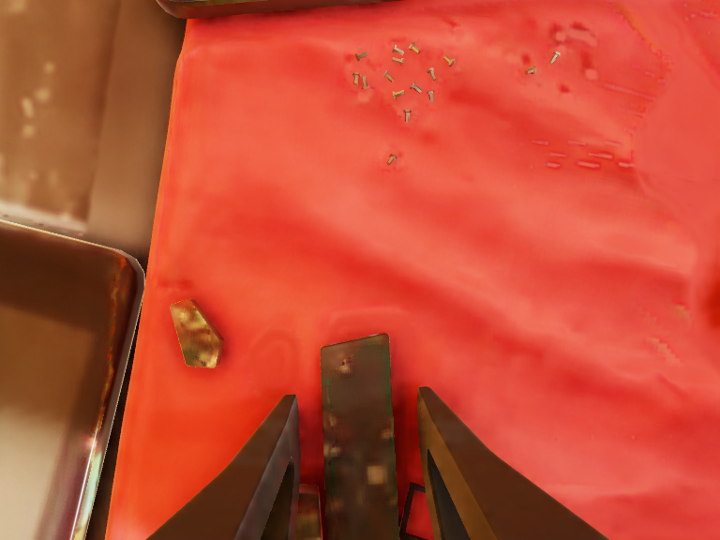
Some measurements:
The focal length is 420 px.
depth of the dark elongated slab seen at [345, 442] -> Approximately 10.6 centimetres
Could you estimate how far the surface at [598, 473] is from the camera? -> Approximately 11.3 centimetres
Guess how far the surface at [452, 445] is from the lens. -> Approximately 7.7 centimetres
